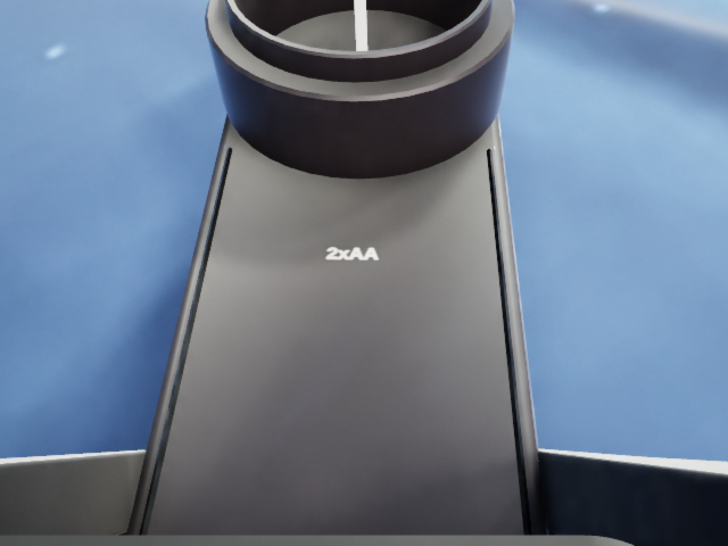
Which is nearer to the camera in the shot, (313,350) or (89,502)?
(89,502)

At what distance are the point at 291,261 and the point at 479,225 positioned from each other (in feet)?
0.105

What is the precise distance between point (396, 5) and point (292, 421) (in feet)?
0.325

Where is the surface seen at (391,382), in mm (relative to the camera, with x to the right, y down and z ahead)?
(4, 16, 110)

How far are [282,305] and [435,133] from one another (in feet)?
0.133

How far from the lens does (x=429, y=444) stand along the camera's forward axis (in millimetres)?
104

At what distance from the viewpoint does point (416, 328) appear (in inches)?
4.57

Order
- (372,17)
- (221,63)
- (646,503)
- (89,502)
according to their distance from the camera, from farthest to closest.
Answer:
(372,17) → (221,63) → (89,502) → (646,503)

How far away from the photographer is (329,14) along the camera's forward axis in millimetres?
167

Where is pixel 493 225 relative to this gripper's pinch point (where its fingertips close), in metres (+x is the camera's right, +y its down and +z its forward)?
(0.024, -0.041, 0.013)

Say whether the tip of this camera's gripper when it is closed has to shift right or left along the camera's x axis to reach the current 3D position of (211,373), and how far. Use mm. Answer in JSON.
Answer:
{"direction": "left", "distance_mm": 19}

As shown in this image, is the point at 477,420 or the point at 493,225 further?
the point at 493,225

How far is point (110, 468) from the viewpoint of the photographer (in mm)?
93

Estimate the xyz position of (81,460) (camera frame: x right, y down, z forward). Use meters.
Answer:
(-0.031, 0.021, 0.086)

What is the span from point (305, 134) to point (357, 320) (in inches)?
1.38

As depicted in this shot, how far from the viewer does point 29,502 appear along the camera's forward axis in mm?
75

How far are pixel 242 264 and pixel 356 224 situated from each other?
20 millimetres

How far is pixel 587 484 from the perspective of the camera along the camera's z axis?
0.265 feet

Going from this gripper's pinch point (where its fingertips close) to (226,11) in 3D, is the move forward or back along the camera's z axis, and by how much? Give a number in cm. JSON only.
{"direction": "forward", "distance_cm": 2.0}

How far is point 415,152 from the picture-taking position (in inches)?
5.30

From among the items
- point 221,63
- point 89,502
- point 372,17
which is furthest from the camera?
point 372,17

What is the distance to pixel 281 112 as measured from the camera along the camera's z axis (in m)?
0.130

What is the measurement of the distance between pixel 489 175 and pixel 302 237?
0.036 meters

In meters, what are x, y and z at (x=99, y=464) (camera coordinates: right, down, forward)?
(-0.031, 0.022, 0.090)

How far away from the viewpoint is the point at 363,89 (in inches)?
4.92

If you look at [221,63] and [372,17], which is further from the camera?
[372,17]

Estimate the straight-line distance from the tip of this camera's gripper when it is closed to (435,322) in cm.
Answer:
2.9
